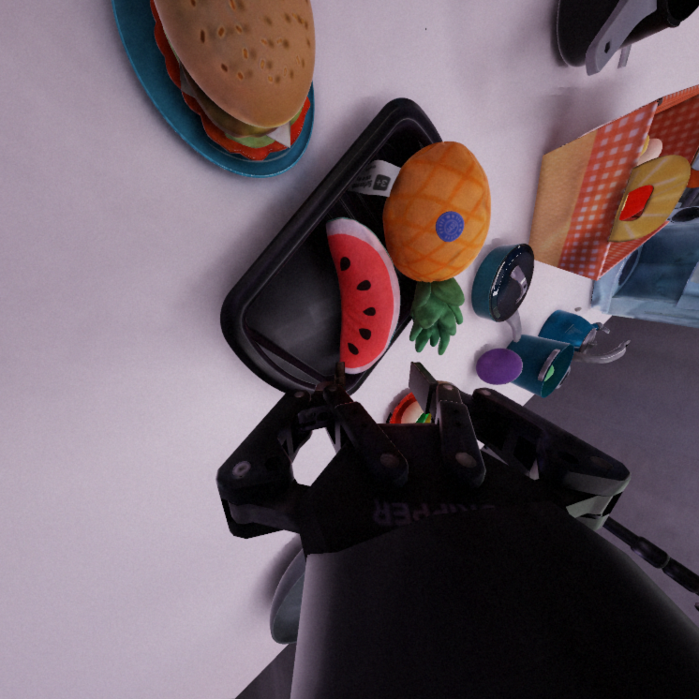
Prompt: What depth would a depth sensor at the camera report for the round pan at pixel [506, 302], in m? Number only.
Response: 0.323

Prompt: For this photo, is the red watermelon toy at pixel [363, 344] or the surface at [553, 141] closer to the camera?
Response: red watermelon toy at pixel [363, 344]

Prompt: dist the pineapple toy at pixel [446, 219] to the blue kettle at pixel [571, 329], in m? Number only.
Response: 0.541

Prompt: closer one? the pineapple toy at pixel [446, 219] / the surface at [204, 540]
Response: pineapple toy at pixel [446, 219]

Prompt: For this image, is the red checkered basket at pixel [579, 177] less than 0.5 metres away from the camera? Reply YES or NO.
Response: YES

